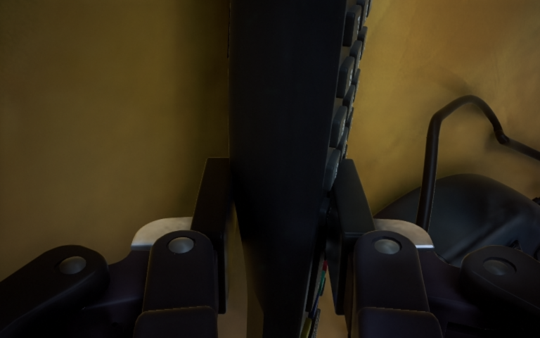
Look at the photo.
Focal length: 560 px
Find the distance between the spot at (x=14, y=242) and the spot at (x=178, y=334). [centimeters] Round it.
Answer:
10
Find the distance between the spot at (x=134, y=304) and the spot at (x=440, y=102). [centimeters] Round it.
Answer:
15
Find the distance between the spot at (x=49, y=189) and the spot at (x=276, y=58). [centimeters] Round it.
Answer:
8
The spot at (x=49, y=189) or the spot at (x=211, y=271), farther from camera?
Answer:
spot at (x=49, y=189)
